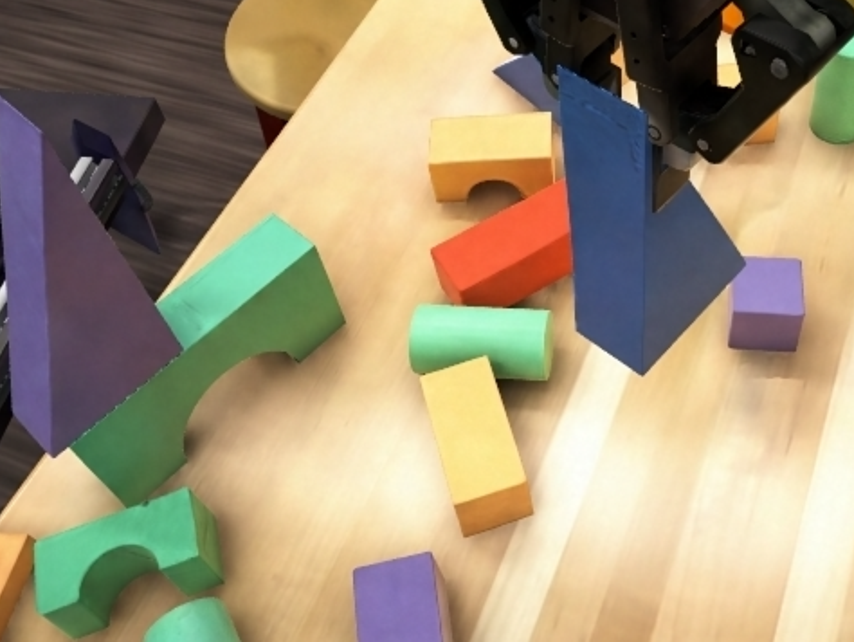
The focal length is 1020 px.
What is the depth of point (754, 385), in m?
0.550
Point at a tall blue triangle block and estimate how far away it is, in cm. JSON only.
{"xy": [683, 265], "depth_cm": 39.6}
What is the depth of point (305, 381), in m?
0.574
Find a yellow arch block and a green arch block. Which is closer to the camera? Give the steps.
Yellow arch block: pixel (532, 143), depth ~ 62.4 cm
Green arch block: pixel (235, 289), depth ~ 52.5 cm
Comparison: 52.5 < 62.4
Closer to the camera: green arch block
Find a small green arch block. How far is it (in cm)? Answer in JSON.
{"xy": [99, 549], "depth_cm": 48.2}
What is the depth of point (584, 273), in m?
0.401
